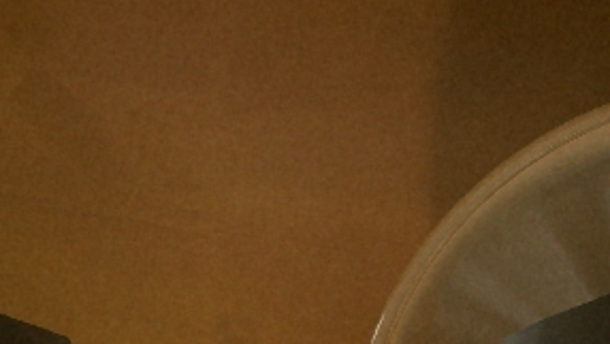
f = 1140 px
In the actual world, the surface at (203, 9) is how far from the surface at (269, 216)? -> 4.5 centimeters
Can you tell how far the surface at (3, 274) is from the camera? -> 23.2 centimeters
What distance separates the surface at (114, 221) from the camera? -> 22.8 centimeters
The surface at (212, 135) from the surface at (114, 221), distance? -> 2.6 centimeters
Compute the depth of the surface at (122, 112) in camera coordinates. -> 23.2 centimeters
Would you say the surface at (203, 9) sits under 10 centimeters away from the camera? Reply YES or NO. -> NO
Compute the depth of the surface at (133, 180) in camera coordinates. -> 22.8 centimeters
